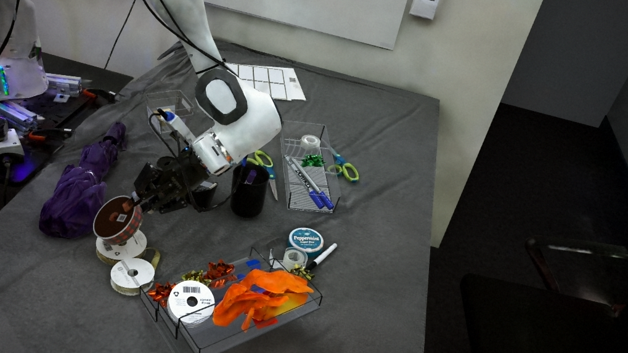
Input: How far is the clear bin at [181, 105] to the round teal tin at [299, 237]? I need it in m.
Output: Approximately 0.54 m.
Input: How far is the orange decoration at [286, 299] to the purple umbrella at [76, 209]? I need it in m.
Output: Approximately 0.50 m.
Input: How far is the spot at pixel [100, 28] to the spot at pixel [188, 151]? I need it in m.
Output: Approximately 1.32 m.
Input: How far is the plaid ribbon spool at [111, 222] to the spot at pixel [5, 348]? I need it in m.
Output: Approximately 0.29 m.
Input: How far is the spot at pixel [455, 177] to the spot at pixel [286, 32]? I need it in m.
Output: Approximately 0.82 m.
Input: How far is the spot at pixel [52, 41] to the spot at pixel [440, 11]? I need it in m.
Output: Approximately 1.48 m.
